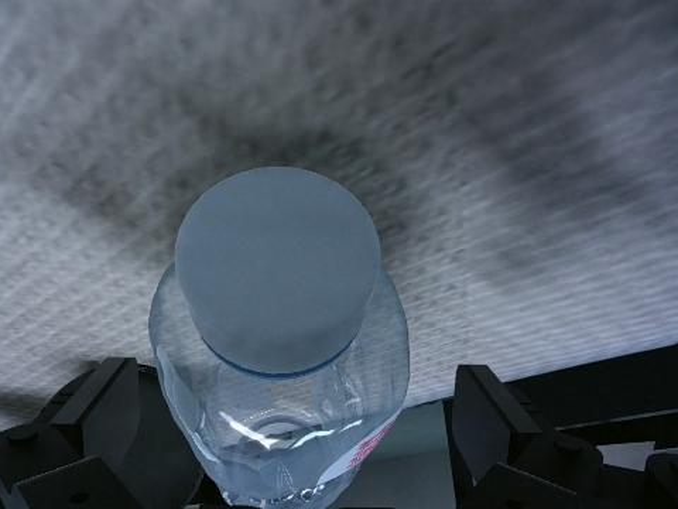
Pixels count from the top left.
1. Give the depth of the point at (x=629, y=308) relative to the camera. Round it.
That's 0.19 m.
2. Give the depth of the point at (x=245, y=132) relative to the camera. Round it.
That's 0.11 m.
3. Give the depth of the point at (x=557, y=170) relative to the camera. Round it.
That's 0.12 m.
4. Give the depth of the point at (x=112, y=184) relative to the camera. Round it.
That's 0.12 m.
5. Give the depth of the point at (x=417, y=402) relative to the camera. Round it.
That's 0.29 m.
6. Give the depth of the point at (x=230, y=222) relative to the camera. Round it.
That's 0.09 m.
